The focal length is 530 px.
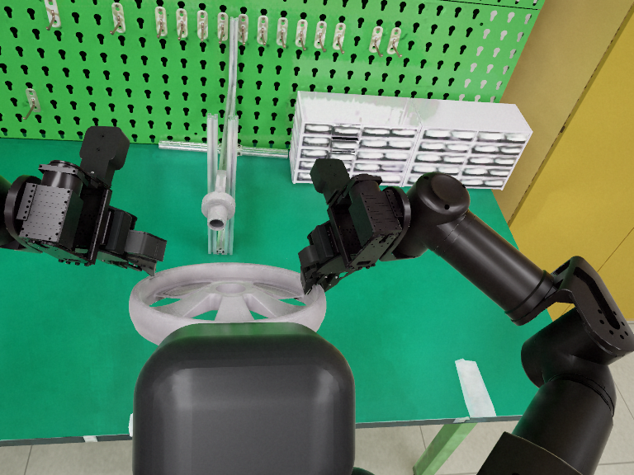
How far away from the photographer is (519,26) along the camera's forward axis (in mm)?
1430

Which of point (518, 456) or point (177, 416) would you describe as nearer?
point (177, 416)

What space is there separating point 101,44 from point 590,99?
4.296 feet

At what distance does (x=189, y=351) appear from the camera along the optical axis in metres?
0.338

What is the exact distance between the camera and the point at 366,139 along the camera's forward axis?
1453mm

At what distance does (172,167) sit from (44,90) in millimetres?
382

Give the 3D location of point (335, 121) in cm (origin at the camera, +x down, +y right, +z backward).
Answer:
(-30.5, 4.9, -139.7)

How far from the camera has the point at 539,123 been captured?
1.648 m

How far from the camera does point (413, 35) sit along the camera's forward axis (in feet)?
4.637

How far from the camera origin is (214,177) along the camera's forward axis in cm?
114.0

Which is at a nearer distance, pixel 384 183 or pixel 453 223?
pixel 453 223

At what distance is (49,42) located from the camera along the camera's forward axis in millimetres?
1322

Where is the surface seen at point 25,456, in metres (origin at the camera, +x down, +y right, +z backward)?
(0.705, -0.939, -1.707)

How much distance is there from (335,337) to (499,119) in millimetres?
802

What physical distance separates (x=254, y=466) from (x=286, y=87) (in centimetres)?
129.0

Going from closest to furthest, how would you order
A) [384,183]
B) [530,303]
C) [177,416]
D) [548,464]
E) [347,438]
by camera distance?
[177,416], [347,438], [548,464], [530,303], [384,183]

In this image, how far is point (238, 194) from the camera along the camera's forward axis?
4.859 ft
